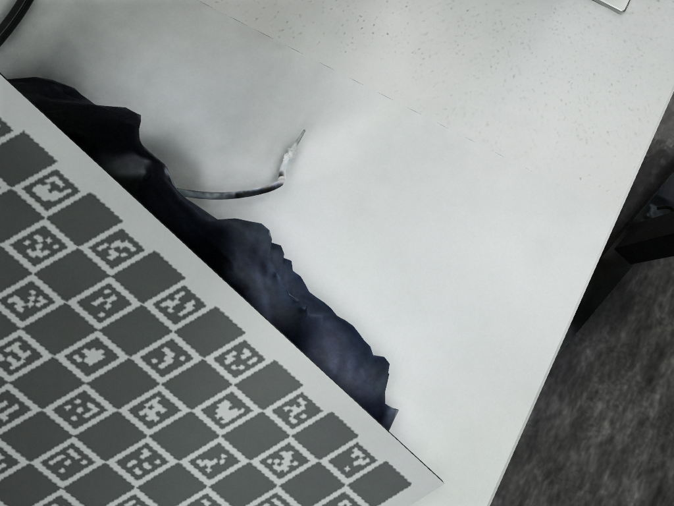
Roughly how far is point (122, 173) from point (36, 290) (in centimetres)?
9.3

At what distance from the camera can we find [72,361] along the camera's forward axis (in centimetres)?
40.9

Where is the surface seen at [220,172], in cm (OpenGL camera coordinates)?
(-9.4, 6.5, -50.5)

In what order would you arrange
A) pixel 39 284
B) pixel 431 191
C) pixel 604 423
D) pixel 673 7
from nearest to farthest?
pixel 39 284
pixel 431 191
pixel 673 7
pixel 604 423

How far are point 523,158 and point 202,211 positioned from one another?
0.269 meters

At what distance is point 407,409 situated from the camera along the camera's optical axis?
0.493 m

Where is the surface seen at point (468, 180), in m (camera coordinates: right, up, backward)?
(0.109, 0.060, -0.518)

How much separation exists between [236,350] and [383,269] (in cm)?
14.4

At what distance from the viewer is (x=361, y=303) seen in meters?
0.500

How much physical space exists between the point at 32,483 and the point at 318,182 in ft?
0.976

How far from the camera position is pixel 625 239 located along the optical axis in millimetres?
1327

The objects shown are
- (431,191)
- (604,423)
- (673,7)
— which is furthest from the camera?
(604,423)

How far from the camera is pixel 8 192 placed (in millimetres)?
393

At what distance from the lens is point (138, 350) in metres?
0.413

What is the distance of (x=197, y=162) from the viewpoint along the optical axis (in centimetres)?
50.5

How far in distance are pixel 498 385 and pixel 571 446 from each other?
100.8 centimetres

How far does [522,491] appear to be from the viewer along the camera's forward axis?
135.6cm

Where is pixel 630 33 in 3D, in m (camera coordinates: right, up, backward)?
(0.256, 0.191, -0.543)

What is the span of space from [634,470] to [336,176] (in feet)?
3.988

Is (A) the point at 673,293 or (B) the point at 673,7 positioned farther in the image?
(A) the point at 673,293

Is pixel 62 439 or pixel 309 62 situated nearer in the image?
pixel 62 439

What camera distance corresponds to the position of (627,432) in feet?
4.548

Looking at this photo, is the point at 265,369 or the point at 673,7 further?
the point at 673,7
